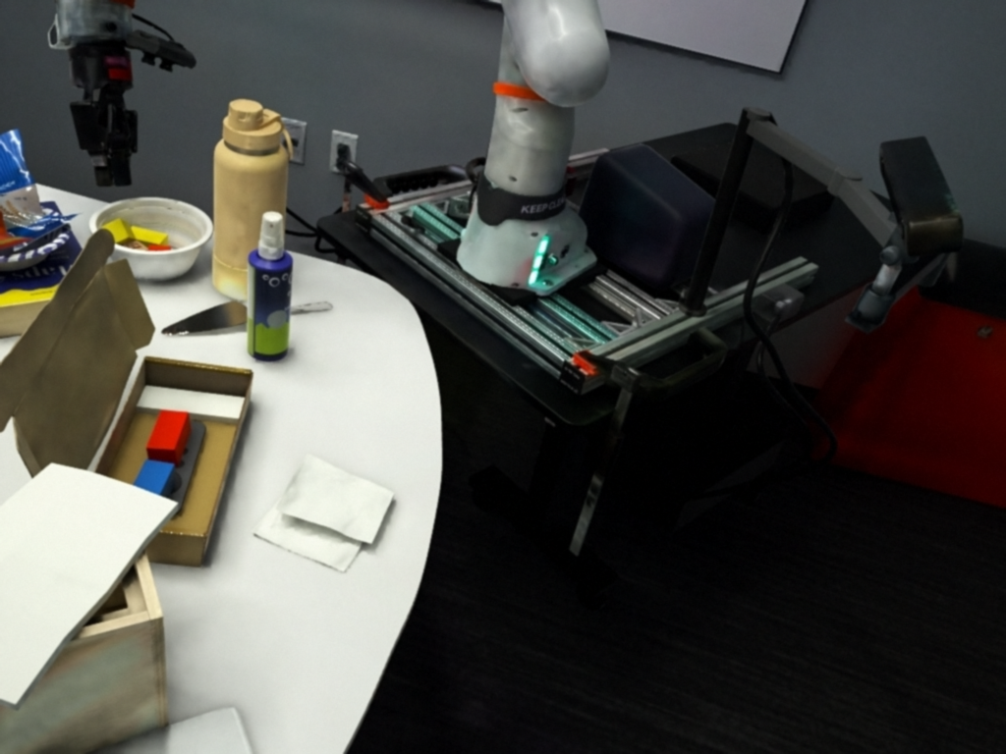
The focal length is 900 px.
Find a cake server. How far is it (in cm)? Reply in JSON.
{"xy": [217, 312], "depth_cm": 116.2}
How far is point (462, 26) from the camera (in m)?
2.178
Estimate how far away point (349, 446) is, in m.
1.030
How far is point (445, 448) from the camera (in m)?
2.231
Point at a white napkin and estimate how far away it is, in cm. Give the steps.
Location: (320, 530)
Edges: (283, 494), (375, 536)
Apparent size = sqrt((375 - 283)^2 + (536 - 494)^2) = 101 px
True size ≈ 10.3 cm
Distance from the camera = focal length * true size / apparent size = 900 * 10.3 / 101 = 91.8 cm
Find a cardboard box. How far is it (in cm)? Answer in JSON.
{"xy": [66, 419], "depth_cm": 84.0}
